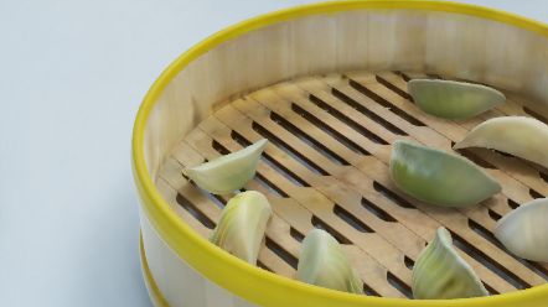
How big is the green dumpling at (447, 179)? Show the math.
Real size ≈ 5.3 cm
Endpoints: (389, 162), (494, 194)
Size in pixels = √((494 - 389)² + (194 - 162)²) = 110 px
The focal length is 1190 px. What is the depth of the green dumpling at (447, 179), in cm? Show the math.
Distance = focal length · real size / size in pixels = 1190 · 5.3 / 110 = 57.3 cm
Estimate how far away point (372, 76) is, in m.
0.692
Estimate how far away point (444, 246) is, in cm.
51.3
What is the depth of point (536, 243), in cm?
54.3
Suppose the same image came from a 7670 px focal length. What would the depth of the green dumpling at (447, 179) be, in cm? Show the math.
Distance = focal length · real size / size in pixels = 7670 · 5.3 / 110 = 369.6 cm
